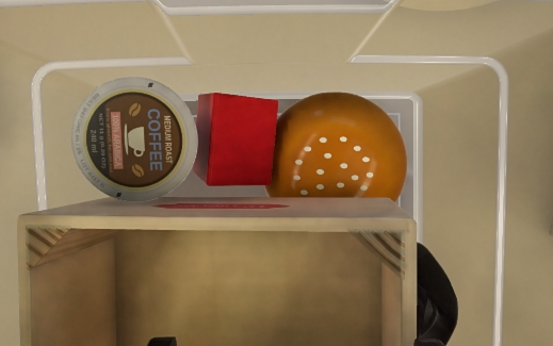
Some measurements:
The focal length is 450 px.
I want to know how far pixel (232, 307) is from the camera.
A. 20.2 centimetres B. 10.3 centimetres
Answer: A
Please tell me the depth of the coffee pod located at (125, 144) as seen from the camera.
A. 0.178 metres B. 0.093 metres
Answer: A
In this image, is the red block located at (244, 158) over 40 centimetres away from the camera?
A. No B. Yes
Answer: A
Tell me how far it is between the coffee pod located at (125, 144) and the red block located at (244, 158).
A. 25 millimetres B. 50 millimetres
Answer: B
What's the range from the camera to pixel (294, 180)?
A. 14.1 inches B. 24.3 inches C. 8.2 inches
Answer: C
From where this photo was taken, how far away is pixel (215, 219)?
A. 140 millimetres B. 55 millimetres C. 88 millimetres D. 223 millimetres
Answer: A
